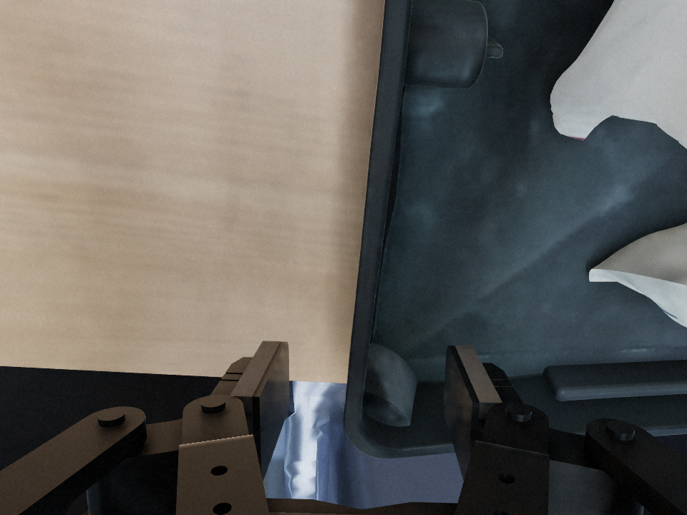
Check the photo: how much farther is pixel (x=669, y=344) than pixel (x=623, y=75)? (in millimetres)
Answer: 100 mm
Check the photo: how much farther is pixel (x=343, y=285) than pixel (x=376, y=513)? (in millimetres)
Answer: 102 mm
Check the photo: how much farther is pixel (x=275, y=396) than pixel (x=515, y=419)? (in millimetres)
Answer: 32 mm
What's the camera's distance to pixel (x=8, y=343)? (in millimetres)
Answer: 183 mm
